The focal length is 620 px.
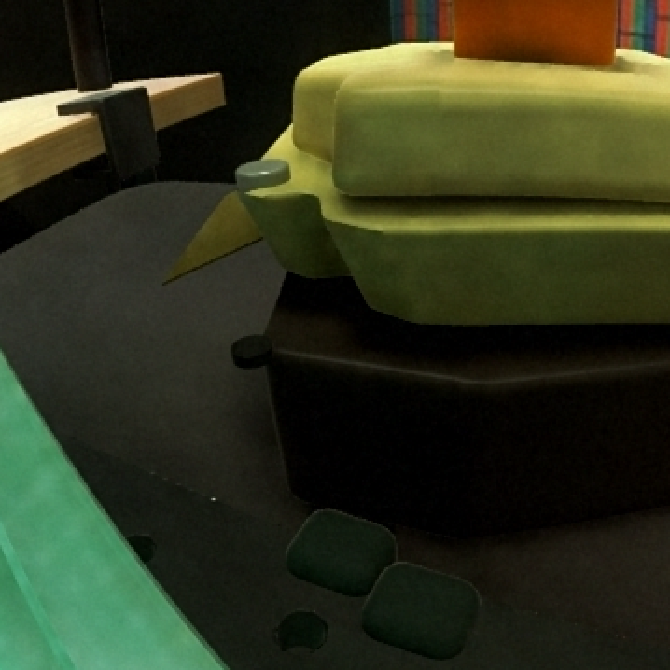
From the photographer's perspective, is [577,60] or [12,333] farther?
[12,333]

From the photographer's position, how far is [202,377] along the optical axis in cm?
12.7

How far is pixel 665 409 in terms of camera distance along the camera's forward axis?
0.07 m

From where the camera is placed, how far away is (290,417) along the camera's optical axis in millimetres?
83

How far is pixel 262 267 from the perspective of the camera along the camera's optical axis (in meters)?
0.17

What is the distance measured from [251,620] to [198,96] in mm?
465

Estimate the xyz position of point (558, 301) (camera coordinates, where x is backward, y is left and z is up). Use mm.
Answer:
(-68, -26, 4)

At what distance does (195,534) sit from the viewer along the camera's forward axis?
0.07m

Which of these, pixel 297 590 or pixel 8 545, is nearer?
pixel 8 545

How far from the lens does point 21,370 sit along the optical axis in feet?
0.45

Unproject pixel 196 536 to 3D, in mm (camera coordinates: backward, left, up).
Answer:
(-74, 18, -25)

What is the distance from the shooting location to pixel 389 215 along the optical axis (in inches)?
2.58

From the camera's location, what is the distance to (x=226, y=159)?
692 millimetres

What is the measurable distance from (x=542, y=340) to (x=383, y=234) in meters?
0.03

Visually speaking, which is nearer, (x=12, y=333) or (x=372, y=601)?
(x=372, y=601)

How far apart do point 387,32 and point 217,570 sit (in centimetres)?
60.9
